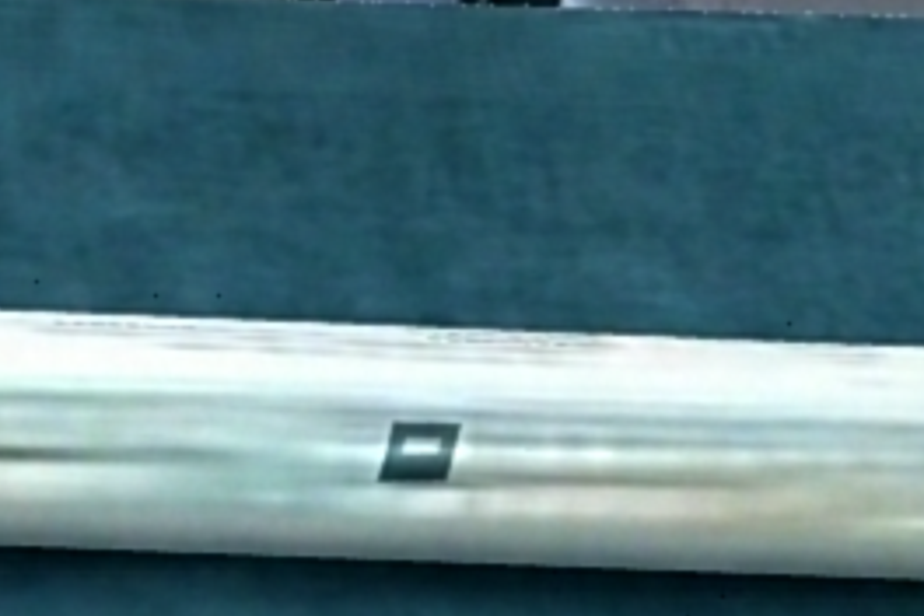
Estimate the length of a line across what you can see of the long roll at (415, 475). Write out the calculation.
Real size ≈ 3.7 cm
Opposite edges: (413, 559), (421, 329)
Size in the image = sqrt((421 - 413)^2 + (559 - 329)^2) = 230 px
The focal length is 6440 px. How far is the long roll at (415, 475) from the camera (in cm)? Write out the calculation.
Distance = focal length * real size / size in the image = 6440 * 3.7 / 230 = 103.6 cm
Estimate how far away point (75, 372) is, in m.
1.019
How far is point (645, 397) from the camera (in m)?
1.036
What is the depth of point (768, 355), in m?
1.047
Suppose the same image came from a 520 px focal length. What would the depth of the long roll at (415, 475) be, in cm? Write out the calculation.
Distance = focal length * real size / size in the image = 520 * 3.7 / 230 = 8.4 cm
